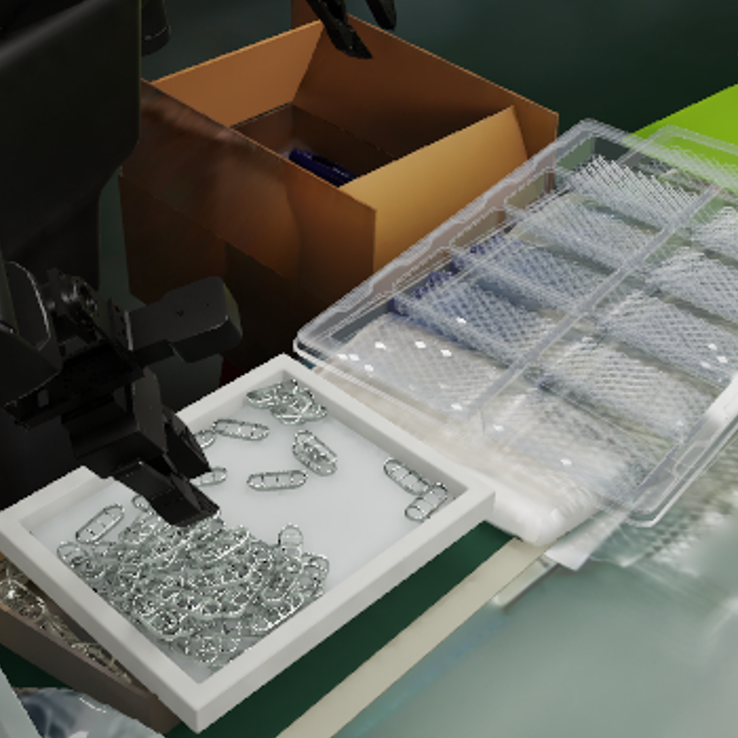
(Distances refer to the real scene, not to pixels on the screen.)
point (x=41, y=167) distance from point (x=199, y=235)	0.74 metres
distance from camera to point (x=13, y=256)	1.37 metres
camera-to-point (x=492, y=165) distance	1.99 metres
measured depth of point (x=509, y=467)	1.41 metres
